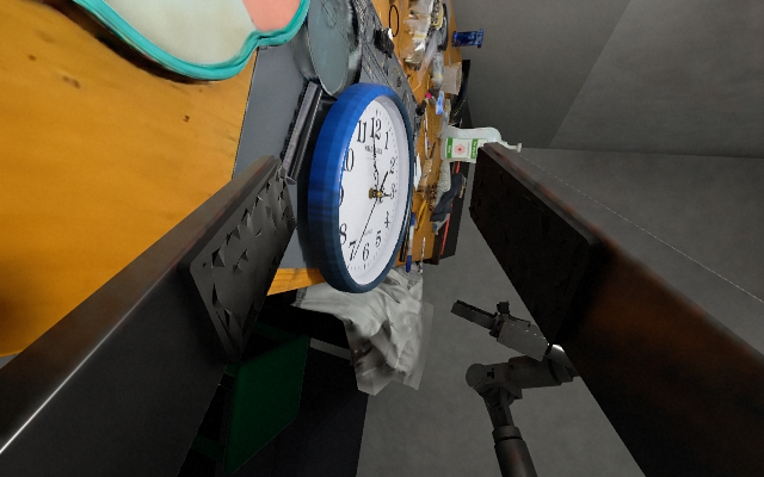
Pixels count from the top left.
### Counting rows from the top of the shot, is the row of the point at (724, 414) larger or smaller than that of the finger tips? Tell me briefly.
The row number is larger for the point at (724, 414).

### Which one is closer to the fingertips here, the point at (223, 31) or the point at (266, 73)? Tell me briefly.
The point at (223, 31) is closer.

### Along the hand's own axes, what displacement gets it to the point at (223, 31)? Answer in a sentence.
The gripper should go 8.8 centimetres left, 4.6 centimetres up and 13.3 centimetres forward.

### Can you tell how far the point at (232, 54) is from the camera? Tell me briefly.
Around 18.5 centimetres.

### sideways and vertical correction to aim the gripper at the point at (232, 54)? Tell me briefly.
Roughly 8.7 centimetres left and 3.4 centimetres up.

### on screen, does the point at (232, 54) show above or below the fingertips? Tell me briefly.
In the 2D image, the point at (232, 54) is above the fingertips.

